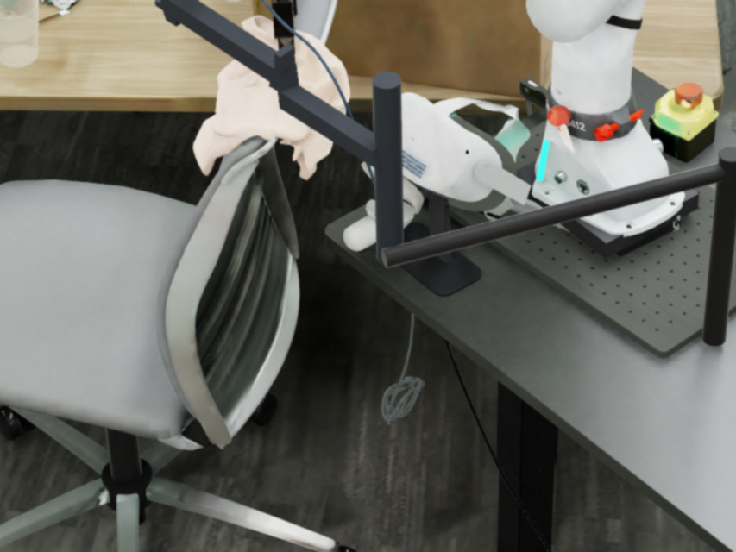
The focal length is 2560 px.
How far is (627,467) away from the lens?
10.682ft

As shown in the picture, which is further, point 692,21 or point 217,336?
point 692,21

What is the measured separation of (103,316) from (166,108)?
1.201 ft

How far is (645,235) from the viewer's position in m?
3.54

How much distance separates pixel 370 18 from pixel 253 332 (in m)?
0.53

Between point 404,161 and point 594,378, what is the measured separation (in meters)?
0.39

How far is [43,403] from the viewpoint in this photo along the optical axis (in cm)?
372.6

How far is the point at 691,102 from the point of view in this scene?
3678mm

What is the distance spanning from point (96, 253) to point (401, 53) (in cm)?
56.8

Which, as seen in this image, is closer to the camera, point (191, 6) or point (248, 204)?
point (191, 6)

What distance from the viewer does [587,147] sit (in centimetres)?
350.5

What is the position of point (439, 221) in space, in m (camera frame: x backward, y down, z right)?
(-3.523, -0.076, 0.099)

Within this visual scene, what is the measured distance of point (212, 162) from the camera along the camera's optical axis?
3.42 metres

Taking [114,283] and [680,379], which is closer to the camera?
[680,379]

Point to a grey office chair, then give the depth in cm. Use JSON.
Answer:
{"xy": [135, 297], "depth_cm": 392.0}

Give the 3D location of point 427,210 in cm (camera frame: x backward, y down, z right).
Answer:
(-365.2, -9.4, 8.5)

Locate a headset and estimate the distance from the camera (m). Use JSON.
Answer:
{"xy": [428, 163], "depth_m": 3.412}

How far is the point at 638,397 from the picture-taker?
335.3 centimetres

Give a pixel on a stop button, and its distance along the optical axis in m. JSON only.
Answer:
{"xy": [672, 117], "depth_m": 3.691}

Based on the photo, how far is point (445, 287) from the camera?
352.1cm
